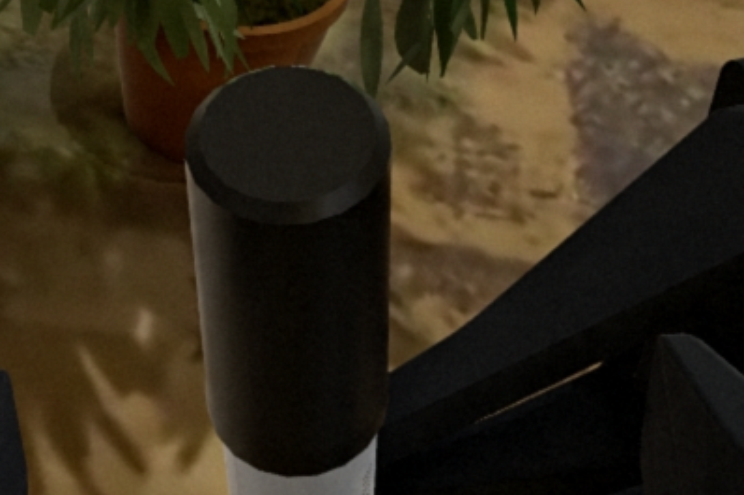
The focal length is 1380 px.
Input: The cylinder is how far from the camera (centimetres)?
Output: roughly 10.2 centimetres
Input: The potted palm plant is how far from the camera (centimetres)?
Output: roughly 77.3 centimetres
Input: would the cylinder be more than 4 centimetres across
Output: no
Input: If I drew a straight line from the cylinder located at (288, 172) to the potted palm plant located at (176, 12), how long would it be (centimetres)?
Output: roughly 67.8 centimetres
